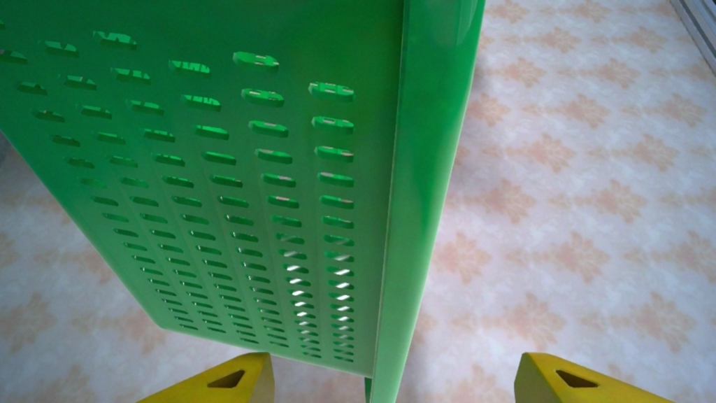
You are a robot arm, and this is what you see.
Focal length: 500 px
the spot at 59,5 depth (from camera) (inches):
3.1
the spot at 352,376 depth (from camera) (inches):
18.1
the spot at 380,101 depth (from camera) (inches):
3.2
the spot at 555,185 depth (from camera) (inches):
22.9
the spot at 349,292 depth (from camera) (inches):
5.4
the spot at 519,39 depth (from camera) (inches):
28.9
